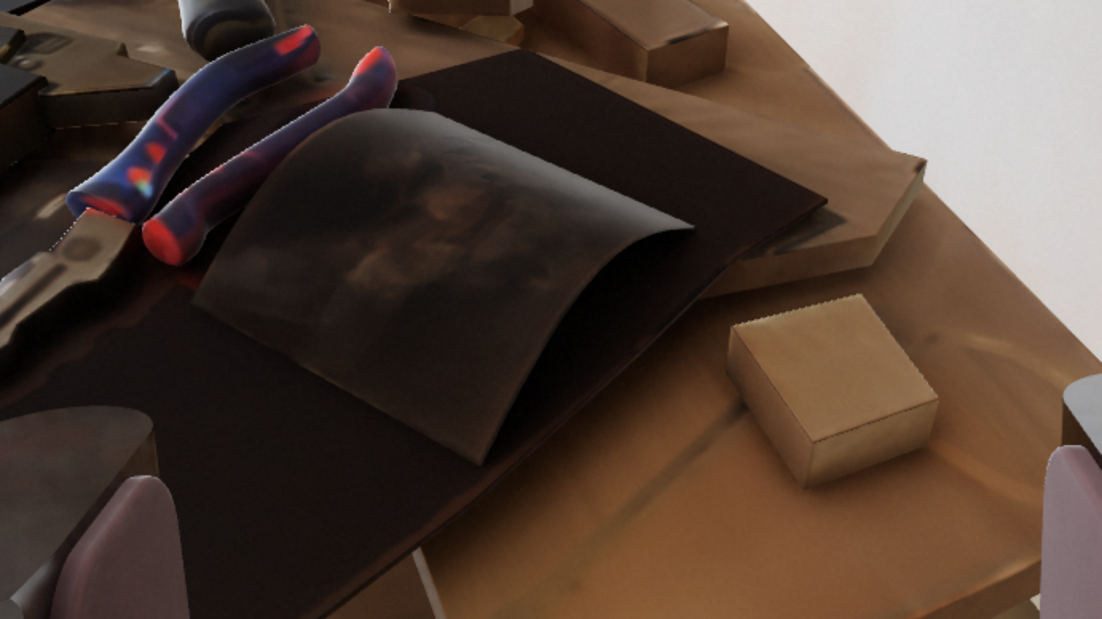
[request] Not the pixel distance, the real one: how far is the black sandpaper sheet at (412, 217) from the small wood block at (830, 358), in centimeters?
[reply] 12.6
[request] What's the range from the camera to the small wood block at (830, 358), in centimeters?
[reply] 36.1
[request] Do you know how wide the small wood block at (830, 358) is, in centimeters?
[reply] 4.7
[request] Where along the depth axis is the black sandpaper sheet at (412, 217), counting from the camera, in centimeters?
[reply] 35.1
